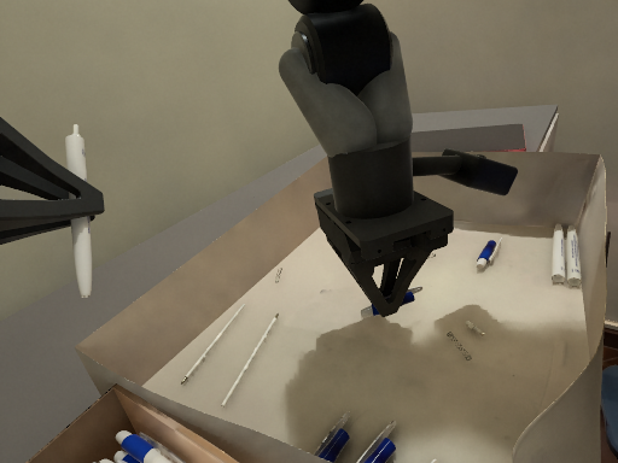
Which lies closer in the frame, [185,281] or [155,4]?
[185,281]

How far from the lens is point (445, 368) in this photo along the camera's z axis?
0.270m

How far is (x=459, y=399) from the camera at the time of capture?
0.246m

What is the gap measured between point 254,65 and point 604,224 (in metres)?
0.834

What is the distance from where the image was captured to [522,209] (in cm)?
40.9

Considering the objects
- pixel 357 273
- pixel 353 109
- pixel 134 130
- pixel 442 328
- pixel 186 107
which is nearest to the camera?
pixel 353 109

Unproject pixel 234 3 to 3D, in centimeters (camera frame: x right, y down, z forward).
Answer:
(-17.5, -53.8, 81.8)

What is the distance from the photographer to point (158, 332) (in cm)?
32.3

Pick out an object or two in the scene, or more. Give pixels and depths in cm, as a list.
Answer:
- finished pen (145, 452): 21.3 cm
- white pen barrel (80, 241): 20.0 cm

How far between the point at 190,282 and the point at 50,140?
416 millimetres

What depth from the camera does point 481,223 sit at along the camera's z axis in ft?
1.451

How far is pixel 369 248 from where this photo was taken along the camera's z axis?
0.682ft

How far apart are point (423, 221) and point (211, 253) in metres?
0.229

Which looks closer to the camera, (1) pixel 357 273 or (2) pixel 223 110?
(1) pixel 357 273

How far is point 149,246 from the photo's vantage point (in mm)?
586

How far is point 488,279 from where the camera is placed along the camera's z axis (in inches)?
13.74

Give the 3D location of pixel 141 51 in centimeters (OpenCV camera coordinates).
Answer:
(-31.6, -34.2, 65.8)

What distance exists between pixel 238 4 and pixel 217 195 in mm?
458
